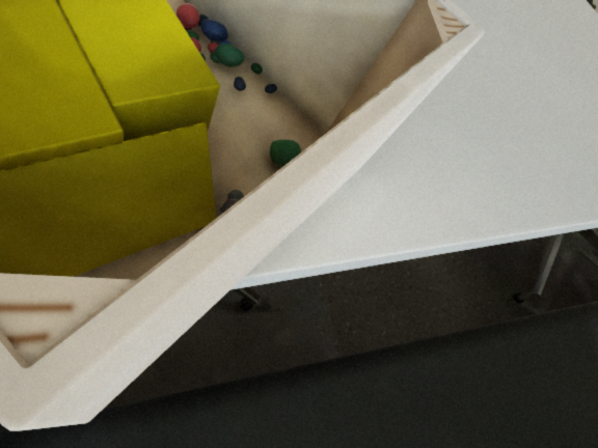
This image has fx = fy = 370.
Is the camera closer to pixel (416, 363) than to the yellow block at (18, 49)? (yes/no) No.
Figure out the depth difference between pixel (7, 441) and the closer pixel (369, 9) The additional distance from the camera to pixel (7, 441), beyond pixel (369, 9), is 6 in.
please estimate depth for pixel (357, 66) The camera sees pixel (357, 66) at a depth of 5 in.
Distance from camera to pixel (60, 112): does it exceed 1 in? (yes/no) Yes.
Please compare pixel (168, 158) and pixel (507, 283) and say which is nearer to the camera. Between pixel (168, 158) and pixel (507, 283), the one more in the foreground is pixel (168, 158).
